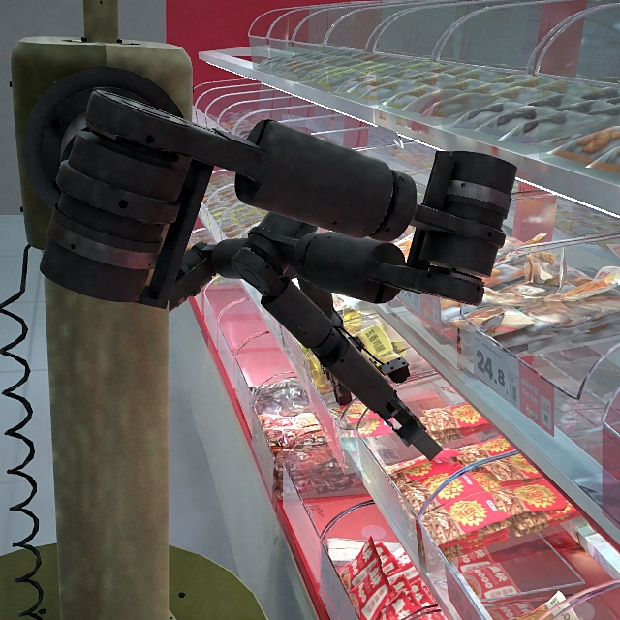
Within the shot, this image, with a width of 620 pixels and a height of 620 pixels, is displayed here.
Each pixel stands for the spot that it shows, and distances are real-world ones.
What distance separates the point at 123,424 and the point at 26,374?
146mm

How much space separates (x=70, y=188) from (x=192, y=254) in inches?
32.16

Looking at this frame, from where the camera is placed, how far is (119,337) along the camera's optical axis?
103.6 cm

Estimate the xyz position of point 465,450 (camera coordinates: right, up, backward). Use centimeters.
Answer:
(23.4, -21.2, -126.7)

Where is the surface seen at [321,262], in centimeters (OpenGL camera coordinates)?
(1.2, 5.1, -89.3)

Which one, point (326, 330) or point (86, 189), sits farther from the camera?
point (326, 330)

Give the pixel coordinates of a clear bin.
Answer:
(391,451)

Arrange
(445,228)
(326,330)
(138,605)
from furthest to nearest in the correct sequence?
(138,605)
(326,330)
(445,228)

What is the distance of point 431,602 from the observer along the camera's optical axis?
119.6 centimetres

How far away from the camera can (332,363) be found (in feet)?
3.324

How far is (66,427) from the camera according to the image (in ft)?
3.550

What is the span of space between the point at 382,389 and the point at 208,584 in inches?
22.92

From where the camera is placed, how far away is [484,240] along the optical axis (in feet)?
2.527

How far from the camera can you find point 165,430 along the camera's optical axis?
1140mm

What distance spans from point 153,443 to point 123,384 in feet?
0.346

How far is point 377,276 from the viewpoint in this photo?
842 millimetres

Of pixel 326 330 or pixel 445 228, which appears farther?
pixel 326 330

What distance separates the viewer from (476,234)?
30.14 inches
